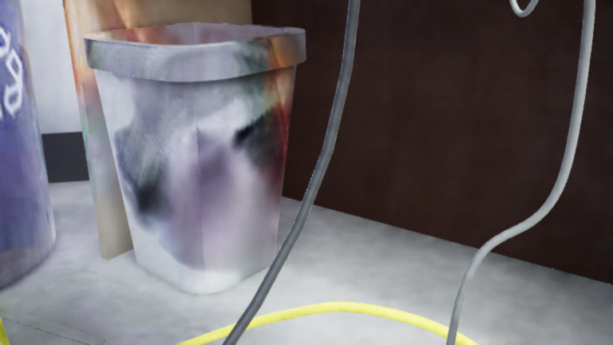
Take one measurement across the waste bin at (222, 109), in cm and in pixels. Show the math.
Actual span ≈ 46.1 cm
Opposite edges: (194, 22), (194, 293)
Apparent span = 293 - 22 = 271 px
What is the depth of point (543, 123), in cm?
91.6
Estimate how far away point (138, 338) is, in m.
0.82
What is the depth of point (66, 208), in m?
1.26
